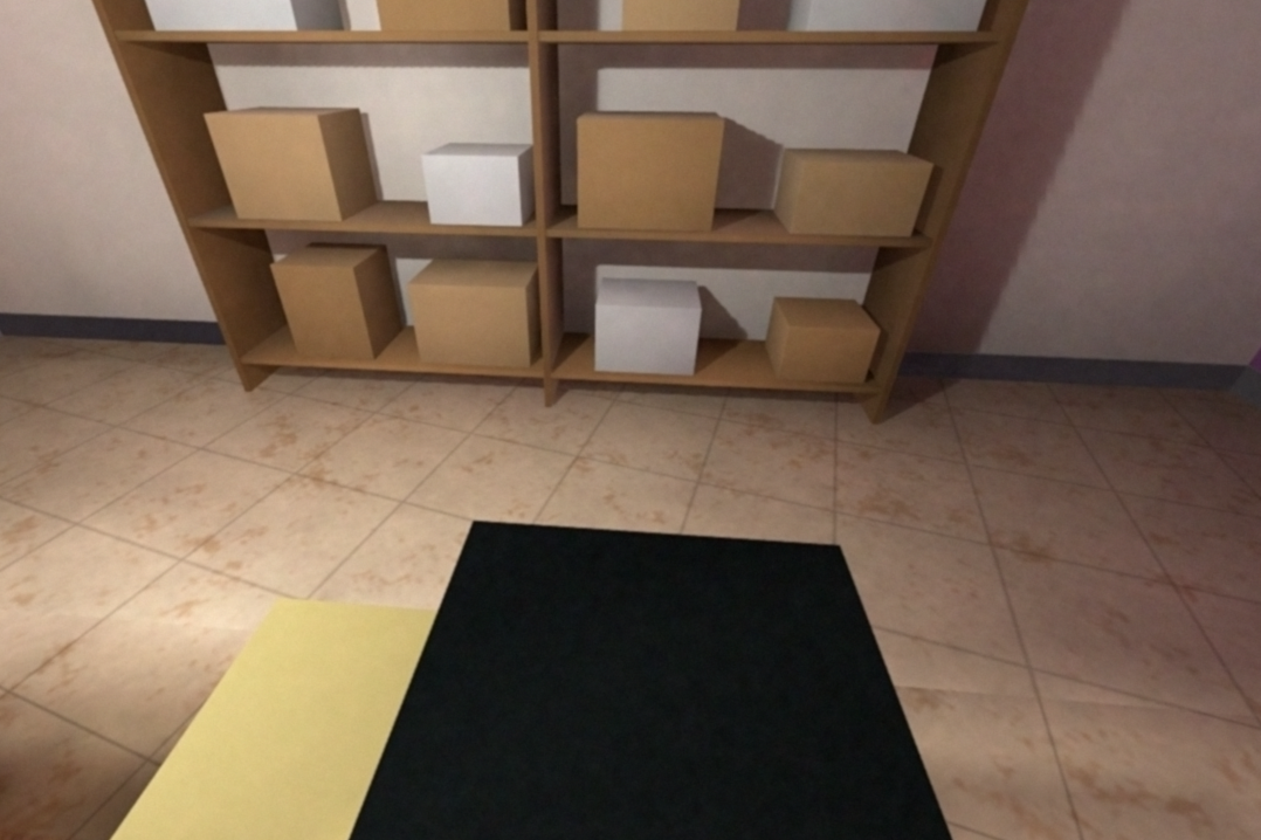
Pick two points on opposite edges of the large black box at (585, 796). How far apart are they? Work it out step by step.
Actual size ≈ 43.8 cm
Endpoints: (370, 782), (946, 821)
Size in the image = √((946 − 370)² + (821 − 782)²) = 577 px
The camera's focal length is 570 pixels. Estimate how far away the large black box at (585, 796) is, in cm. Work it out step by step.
Distance = focal length × actual size / size in the image = 570 × 43.8 / 577 = 43.3 cm
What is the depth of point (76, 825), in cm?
97.6
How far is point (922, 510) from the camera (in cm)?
166.3
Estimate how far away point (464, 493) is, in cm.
172.3
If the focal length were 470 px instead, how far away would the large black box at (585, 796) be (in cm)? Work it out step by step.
Distance = focal length × actual size / size in the image = 470 × 43.8 / 577 = 35.7 cm
